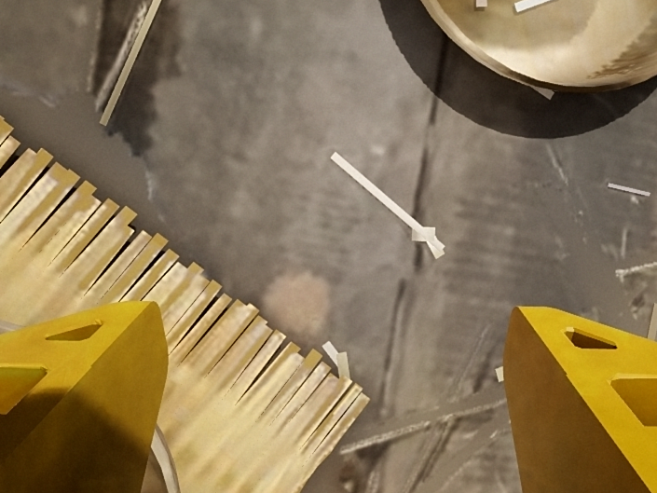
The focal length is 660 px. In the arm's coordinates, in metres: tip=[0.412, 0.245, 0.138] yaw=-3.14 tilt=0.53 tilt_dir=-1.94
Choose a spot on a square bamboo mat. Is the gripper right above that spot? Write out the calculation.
Square bamboo mat: pixel (288, 484)
Going straight down, the gripper lands at: (255, 197)
Gap right in the picture ≈ 0.013 m
Gap up in the picture ≈ -0.119 m
Picture right, in the arm's axes = (cos(yaw), sin(yaw)) = (cos(-3.14), sin(-3.14)) = (-1.000, -0.002)
Picture up, in the arm's axes = (-sin(yaw), cos(yaw)) = (0.002, -1.000)
Move = gap right × picture right + gap up × picture up = 0.013 × (-1.000, -0.002) + (-0.119) × (0.002, -1.000) = (-0.013, 0.119) m
New position = tip + move = (0.412, 0.245) + (-0.013, 0.119) = (0.399, 0.364) m
Distance to move = √((-0.013)² + 0.119²) = 0.120 m
Lined up (within 0.02 m)? 0.120 ≥ 0.02, so no
